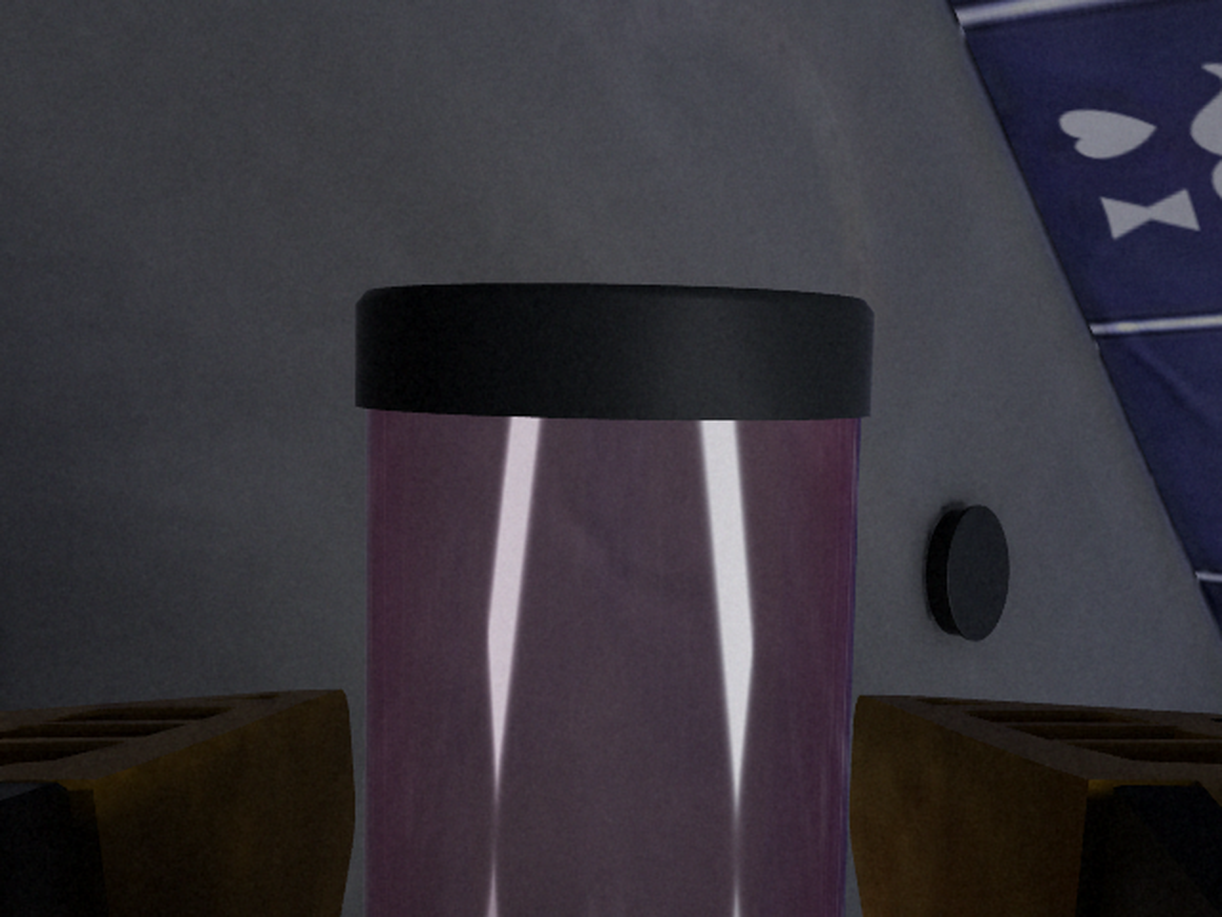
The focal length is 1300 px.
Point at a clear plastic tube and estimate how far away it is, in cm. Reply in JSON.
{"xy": [694, 560], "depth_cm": 8.9}
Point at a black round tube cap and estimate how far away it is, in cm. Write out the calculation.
Pixel: (984, 564)
Edges: (968, 508), (968, 639)
Size in the image = 639 − 508 = 131 px
Physical size ≈ 4.0 cm
Distance from the camera = focal length × physical size / size in the image = 1300 × 4.0 / 131 = 39.7 cm
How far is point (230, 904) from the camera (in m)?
0.078
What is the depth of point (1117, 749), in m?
0.073
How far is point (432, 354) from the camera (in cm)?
9.0
